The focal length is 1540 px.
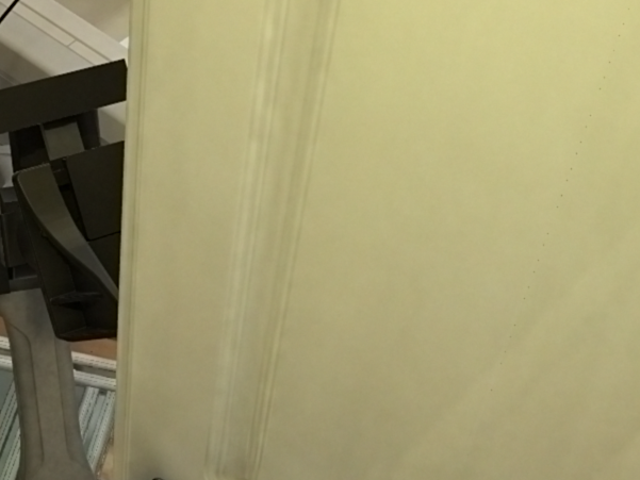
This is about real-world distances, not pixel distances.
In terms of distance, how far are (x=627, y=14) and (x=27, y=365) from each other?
901 millimetres

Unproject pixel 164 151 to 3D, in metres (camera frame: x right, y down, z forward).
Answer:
(-0.066, -0.038, 0.664)

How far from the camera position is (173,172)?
2.202 ft

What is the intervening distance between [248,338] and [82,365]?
91.8 centimetres

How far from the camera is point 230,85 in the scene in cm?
61.6

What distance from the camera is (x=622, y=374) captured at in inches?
24.52

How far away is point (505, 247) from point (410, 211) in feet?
0.135

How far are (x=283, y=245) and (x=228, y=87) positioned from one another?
90mm

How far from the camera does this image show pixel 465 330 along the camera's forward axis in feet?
2.135

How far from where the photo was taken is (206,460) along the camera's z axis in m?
0.826

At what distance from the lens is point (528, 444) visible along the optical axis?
0.685 m

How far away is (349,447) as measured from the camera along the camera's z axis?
0.753 m

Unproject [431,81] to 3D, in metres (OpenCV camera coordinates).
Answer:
(0.041, -0.058, 0.562)

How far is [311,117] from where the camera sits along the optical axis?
2.000ft

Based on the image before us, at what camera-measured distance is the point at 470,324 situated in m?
0.647

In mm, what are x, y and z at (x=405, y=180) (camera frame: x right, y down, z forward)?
(34, -23, 605)
